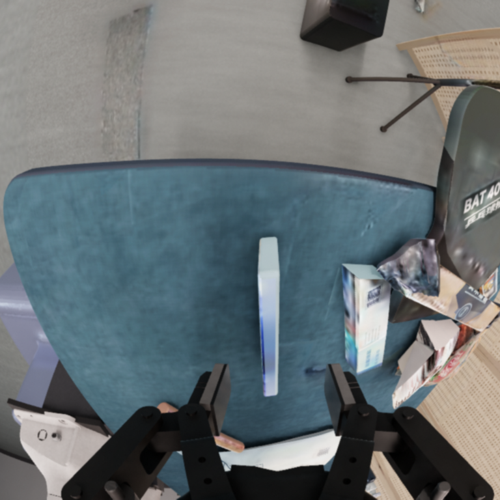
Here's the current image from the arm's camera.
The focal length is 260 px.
to reach the flat rectangular box near (267, 263) the gripper should move how much each direction in its frame
0.7cm left / 5.7cm up / 4.9cm forward
What's the forward offset of the spot at pixel (124, 370) from the fingertips along the tool axis?
10.2cm
What does the arm have to do, in the gripper's frame, to bring its fingertips to the dark racket case near (467, 217)?
20.2cm right / 9.1cm up / 11.2cm forward
What's the sideways correction so the jaws line up with the long brown package near (428, 277)?
12.4cm right
tool tip to the spot at pixel (137, 388), in tool frame
17.6cm left / 12.1cm down / 11.6cm forward
left or right for the spot at pixel (124, 370)
left
Tool tip moves 3cm along its heading. Still short of the long brown package near (428, 277) afterwards? Reply YES or NO.
YES
If the hand keeps moving straight where it points, how far until the fingertips are level with the spot at pixel (423, 208)?
11.8cm
